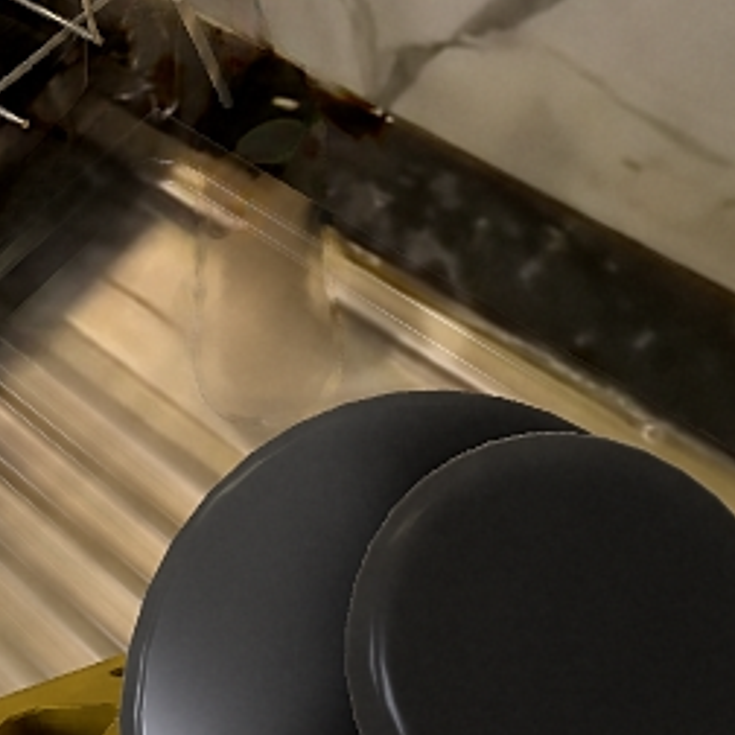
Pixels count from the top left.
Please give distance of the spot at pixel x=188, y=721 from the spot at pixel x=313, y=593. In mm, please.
8 millimeters

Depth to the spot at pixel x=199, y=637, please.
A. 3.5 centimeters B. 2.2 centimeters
A. 3.5 centimeters

